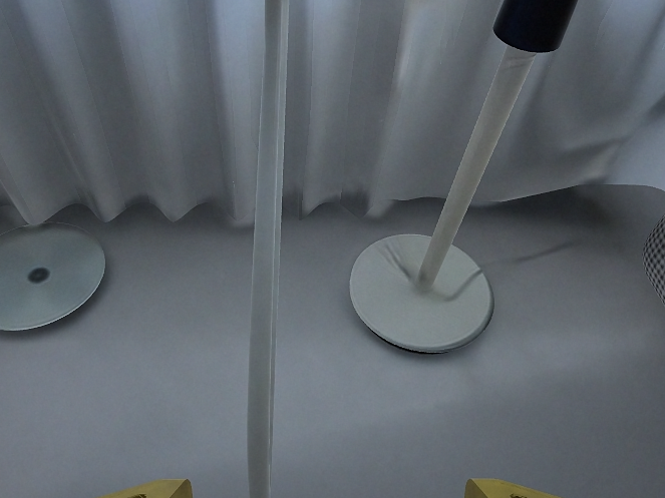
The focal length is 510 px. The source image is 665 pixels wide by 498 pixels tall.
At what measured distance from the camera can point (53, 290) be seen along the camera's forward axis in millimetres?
1077

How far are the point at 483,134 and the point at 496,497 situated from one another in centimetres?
76.4

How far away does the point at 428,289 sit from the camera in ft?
3.681

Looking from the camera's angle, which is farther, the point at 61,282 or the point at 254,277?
the point at 61,282

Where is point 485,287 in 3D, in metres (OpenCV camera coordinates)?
(0.346, 0.086, 1.156)

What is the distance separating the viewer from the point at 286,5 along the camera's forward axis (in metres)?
0.411

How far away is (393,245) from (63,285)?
2.406 feet

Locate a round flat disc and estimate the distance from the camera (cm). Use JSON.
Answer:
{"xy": [49, 286], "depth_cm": 108.3}

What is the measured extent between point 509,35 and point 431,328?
0.610 m

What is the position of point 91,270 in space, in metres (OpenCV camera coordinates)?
(-0.527, 0.046, 1.120)

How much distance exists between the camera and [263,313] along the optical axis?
149 mm

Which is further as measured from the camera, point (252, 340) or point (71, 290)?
point (71, 290)

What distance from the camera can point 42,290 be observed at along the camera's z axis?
1.075m

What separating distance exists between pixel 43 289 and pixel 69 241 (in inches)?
5.34

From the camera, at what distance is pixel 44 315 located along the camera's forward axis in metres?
1.036

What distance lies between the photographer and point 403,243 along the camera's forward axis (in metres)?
1.221

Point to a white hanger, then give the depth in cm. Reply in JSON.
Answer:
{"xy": [278, 13], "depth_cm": 19.3}

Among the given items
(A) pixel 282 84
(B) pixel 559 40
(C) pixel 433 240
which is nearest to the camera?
(A) pixel 282 84

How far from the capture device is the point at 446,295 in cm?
112.8
